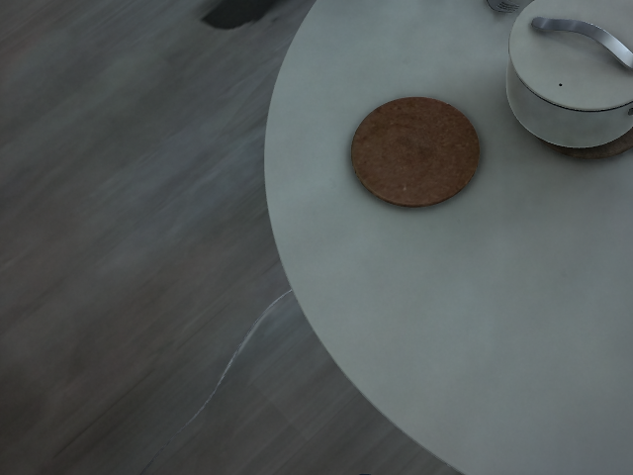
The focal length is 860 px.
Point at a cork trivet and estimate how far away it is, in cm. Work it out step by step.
Location: (413, 171)
Edges: (351, 152), (479, 152)
Size in the image = 479 - 351 = 128 px
True size ≈ 18.2 cm
Distance from the camera = focal length * true size / size in the image = 860 * 18.2 / 128 = 122.3 cm
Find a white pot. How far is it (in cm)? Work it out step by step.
Location: (558, 124)
Edges: (506, 90), (623, 134)
Size in the image = sqrt((623 - 506)^2 + (134 - 90)^2) = 125 px
True size ≈ 16.8 cm
Distance from the camera = focal length * true size / size in the image = 860 * 16.8 / 125 = 115.6 cm
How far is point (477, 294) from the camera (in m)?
1.135
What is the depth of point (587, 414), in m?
1.050
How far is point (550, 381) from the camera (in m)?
1.073
